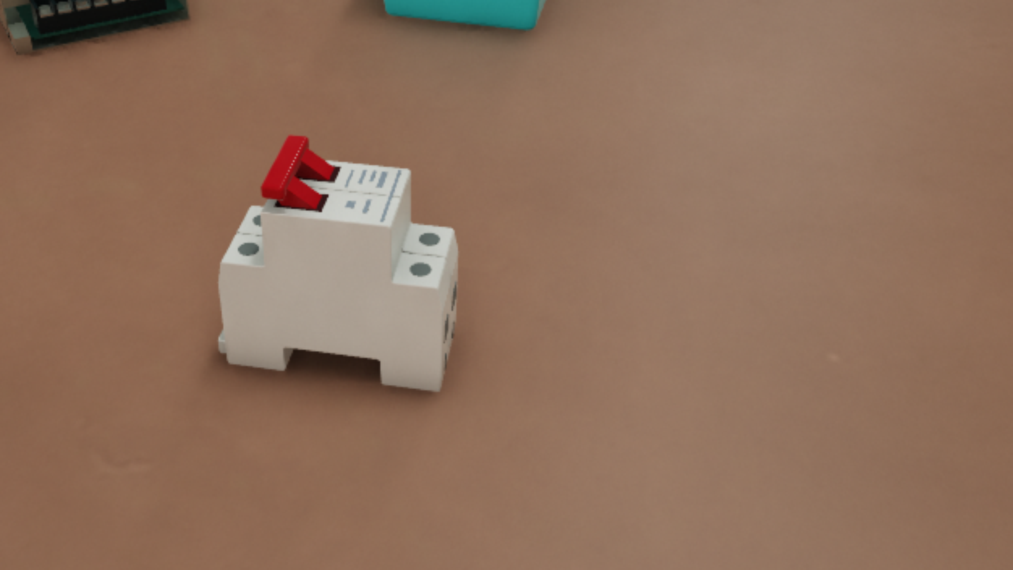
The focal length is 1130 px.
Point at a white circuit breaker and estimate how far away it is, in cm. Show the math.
Location: (321, 271)
Edge pixels: (230, 245), (457, 276)
Size in pixels = sqrt((457 - 230)**2 + (276 - 245)**2) = 229 px
True size ~ 8.2 cm
Depth = focal length * true size / size in pixels = 1130 * 8.2 / 229 = 40.5 cm
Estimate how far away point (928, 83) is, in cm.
60.2
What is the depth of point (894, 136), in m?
0.558
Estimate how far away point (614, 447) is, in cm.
39.1
